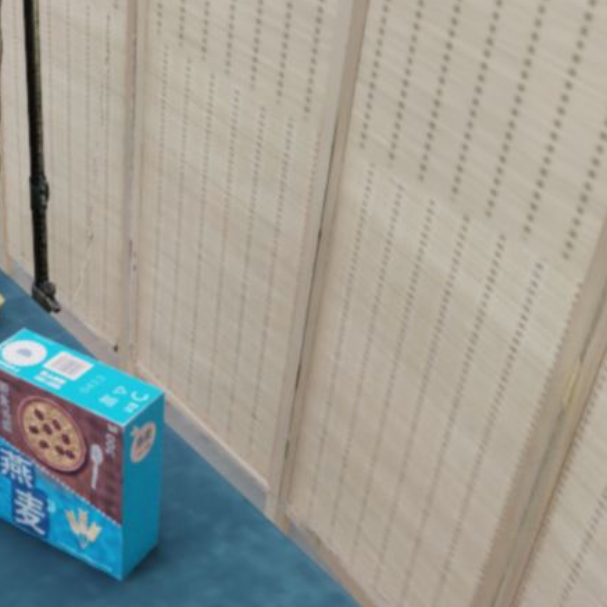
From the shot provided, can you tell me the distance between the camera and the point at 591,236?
4.095 feet

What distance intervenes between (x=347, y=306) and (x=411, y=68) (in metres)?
0.374

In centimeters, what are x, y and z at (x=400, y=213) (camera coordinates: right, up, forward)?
(12.4, 11.5, 152.1)

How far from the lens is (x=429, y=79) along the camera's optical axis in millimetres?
1421

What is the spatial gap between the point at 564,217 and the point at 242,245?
0.700m

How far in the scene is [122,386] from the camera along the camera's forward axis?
2.666 feet

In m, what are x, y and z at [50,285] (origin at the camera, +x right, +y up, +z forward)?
(-0.431, 0.032, 1.881)

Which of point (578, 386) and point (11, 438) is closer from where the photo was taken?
point (11, 438)

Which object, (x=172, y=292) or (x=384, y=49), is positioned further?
(x=172, y=292)

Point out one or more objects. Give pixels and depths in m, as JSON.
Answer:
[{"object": "snack box", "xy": [86, 409], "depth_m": 0.785}]

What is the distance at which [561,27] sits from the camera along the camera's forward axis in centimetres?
123.1

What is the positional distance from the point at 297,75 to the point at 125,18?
0.452 metres

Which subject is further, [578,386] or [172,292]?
[172,292]

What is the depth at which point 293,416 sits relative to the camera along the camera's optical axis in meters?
1.875

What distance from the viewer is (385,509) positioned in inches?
66.81

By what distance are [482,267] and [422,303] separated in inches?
5.33

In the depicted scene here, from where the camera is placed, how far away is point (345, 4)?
152.7 cm

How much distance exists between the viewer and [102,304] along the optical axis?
231.6 centimetres
